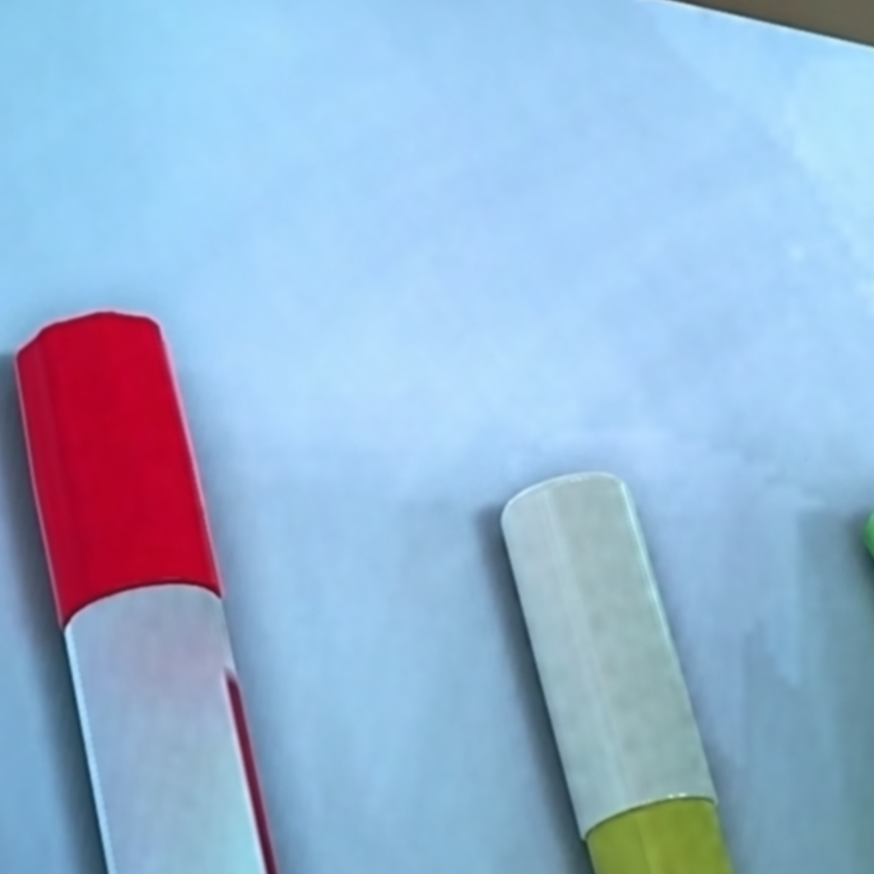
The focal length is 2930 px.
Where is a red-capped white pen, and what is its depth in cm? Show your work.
Pixel: (188, 829)
Edges: (93, 790), (252, 758)
Apparent span = sqrt((252 - 93)^2 + (790 - 758)^2) = 162 px
Real span: about 1.5 cm
Distance from the camera = focal length * real span / apparent span = 2930 * 1.5 / 162 = 27.1 cm
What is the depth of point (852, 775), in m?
0.35
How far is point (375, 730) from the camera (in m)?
0.31
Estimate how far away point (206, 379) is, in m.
0.32
